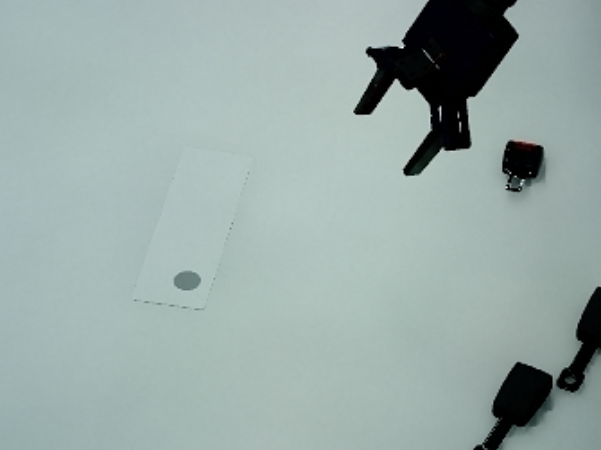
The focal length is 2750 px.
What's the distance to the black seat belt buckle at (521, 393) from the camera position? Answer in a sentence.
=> In this image, the depth of the black seat belt buckle at (521, 393) is roughly 3.32 meters.
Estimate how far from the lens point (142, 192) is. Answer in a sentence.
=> Point (142, 192) is at a depth of 3.62 meters.
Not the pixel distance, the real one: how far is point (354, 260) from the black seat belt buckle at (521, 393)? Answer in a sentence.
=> Taking depth into account, point (354, 260) and the black seat belt buckle at (521, 393) are 0.33 meters apart.
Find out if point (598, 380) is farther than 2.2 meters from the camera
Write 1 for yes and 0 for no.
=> 1
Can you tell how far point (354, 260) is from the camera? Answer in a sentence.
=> Relative to the camera, point (354, 260) sits at a depth of 3.53 meters.
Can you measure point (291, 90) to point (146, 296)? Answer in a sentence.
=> Taking depth into account, point (291, 90) and point (146, 296) are 0.44 meters apart.
